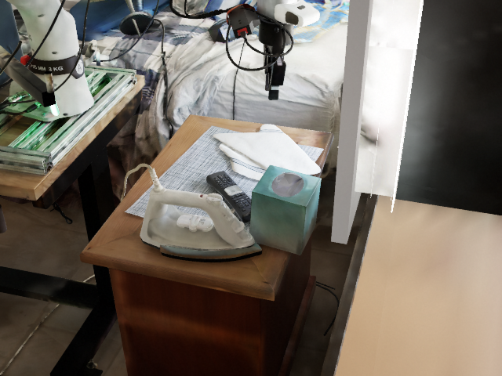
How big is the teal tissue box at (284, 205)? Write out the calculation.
Actual size ≈ 16.7 cm
Endpoints: (273, 247), (294, 170)
Size in pixels = √((294 - 273)² + (247 - 170)²) = 80 px
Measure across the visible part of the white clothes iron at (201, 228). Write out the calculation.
Actual size ≈ 25.4 cm
Endpoints: (146, 207), (261, 252)
Size in pixels = √((261 - 146)² + (252 - 207)²) = 123 px
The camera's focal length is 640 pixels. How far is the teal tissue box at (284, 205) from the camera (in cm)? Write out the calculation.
Depth = focal length · actual size / size in pixels = 640 · 16.7 / 80 = 133.6 cm
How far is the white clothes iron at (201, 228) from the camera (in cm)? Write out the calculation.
Depth = focal length · actual size / size in pixels = 640 · 25.4 / 123 = 132.2 cm
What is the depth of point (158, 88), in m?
2.071
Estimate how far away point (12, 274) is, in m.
2.055
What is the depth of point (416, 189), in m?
1.286
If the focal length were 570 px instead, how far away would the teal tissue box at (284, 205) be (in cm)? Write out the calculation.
Depth = focal length · actual size / size in pixels = 570 · 16.7 / 80 = 119.0 cm
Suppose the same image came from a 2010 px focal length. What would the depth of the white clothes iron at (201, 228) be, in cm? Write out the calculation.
Depth = focal length · actual size / size in pixels = 2010 · 25.4 / 123 = 415.1 cm
